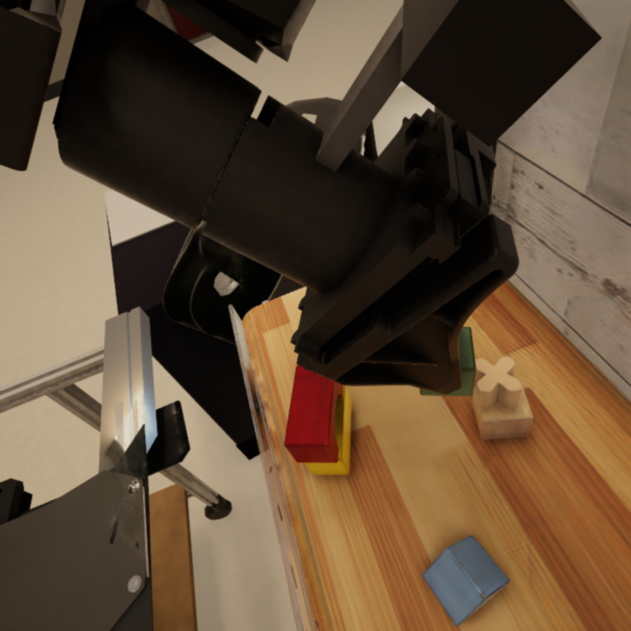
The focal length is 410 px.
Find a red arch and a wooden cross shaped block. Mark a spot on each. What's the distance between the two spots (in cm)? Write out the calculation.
Red arch: pixel (312, 440), depth ≈ 25.6 cm
Wooden cross shaped block: pixel (502, 390), depth ≈ 25.8 cm
Difference across the image ≈ 12.4 cm
Depth difference = 25.8 - 25.6 = 0.2 cm
Total distance = √(difference across the image² + depth difference²) = √(12.4² + 0.2²) = 12.4 cm
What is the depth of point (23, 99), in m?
0.096
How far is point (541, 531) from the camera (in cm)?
24.6
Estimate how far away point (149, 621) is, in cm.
24.8
